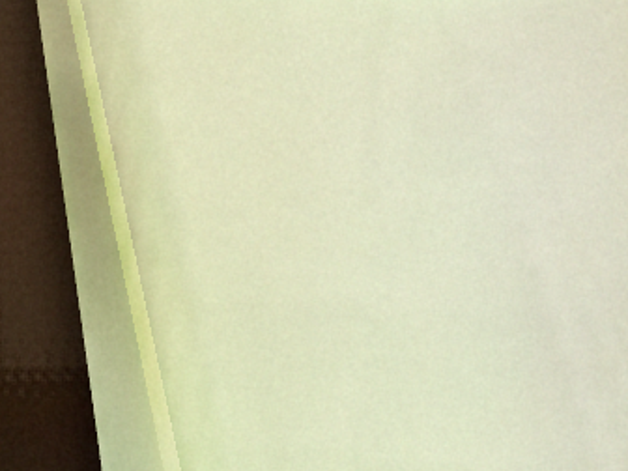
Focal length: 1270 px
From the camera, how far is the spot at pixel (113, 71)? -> 0.081 meters.
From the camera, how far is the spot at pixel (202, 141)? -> 0.081 meters.
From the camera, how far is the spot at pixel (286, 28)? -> 0.080 meters.
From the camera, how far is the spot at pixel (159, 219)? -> 0.082 meters.
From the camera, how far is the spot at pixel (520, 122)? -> 0.082 meters.
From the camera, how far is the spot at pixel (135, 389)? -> 0.091 meters.
